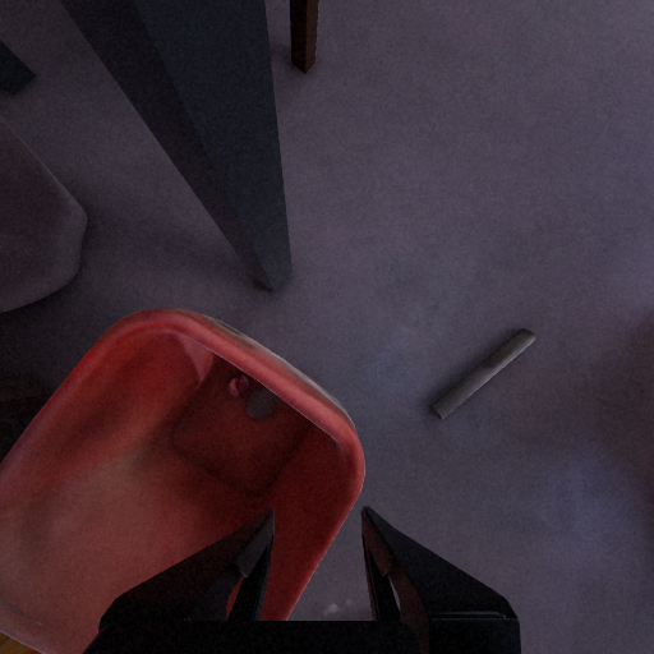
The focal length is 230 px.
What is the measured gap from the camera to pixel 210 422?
31.0cm

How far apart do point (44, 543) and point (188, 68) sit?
11.36 inches

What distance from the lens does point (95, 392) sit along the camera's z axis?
15.8 cm

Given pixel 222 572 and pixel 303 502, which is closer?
pixel 222 572

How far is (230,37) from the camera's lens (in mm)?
73

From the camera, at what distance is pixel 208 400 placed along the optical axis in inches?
12.18

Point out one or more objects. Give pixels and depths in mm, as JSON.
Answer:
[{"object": "grey tube", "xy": [478, 371], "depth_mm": 360}]

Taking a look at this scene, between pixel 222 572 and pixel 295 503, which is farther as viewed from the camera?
pixel 295 503

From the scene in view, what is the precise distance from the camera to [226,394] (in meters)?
0.314

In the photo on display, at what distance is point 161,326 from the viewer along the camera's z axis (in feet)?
0.501

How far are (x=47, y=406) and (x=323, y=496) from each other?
18.8 cm

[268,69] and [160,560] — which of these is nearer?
[268,69]

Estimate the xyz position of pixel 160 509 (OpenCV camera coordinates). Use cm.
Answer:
(-16.0, 17.5, 22.6)

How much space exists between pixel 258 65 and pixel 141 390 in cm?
23.2

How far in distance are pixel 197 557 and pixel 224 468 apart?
272 millimetres

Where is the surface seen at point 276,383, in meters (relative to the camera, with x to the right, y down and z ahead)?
(-0.033, 0.038, 0.155)

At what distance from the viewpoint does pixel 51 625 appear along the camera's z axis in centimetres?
13.6

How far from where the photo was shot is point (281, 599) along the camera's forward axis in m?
0.149
